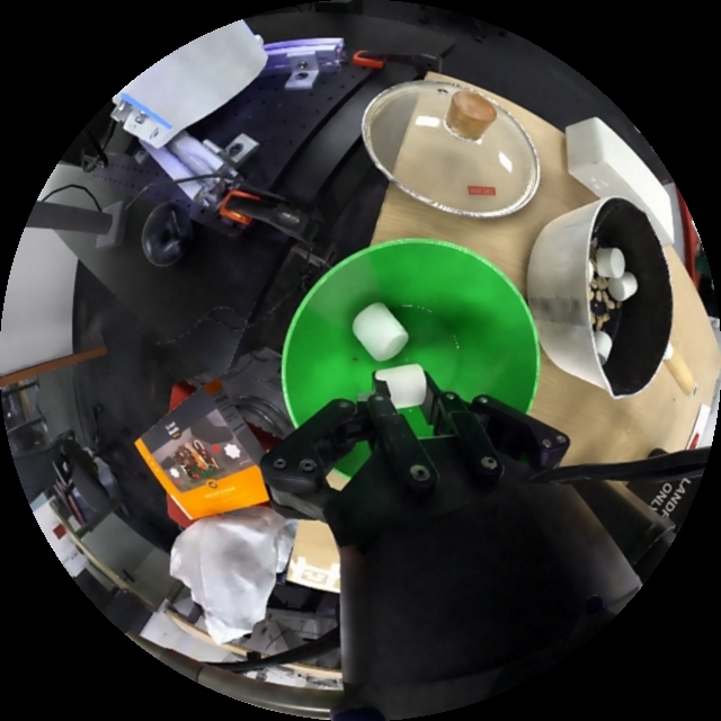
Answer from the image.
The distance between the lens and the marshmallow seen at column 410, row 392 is 6 in.
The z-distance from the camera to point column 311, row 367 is 6 in.
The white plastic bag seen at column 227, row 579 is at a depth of 12 in.
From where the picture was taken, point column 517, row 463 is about 3 in away.
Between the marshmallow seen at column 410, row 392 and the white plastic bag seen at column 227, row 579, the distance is 21 in.
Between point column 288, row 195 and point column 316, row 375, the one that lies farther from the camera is point column 288, row 195.
